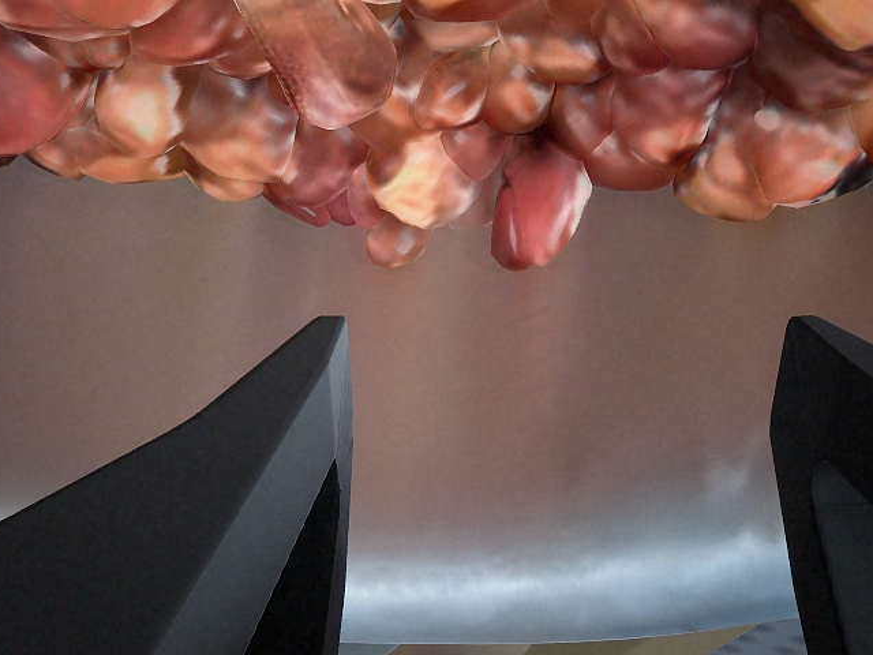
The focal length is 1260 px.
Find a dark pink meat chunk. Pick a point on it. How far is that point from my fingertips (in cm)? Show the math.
Where the fingertips would meet: pixel (564, 370), depth ≈ 12.3 cm
Dark pink meat chunk: pixel (310, 59), depth ≈ 23.1 cm
Forward = object depth − fingertip depth = 23.1 − 12.3 = 10.8 cm
Right of the fingertips ≈ -3.8 cm
Down from the fingertips ≈ -5.3 cm
Straight-line distance = √(forward² + right² + down²) = √(10.8² + (-3.8)² + (-5.3)²) = 12.6 cm
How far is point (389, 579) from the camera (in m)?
0.250
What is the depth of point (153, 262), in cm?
28.4
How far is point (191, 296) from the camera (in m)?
0.282
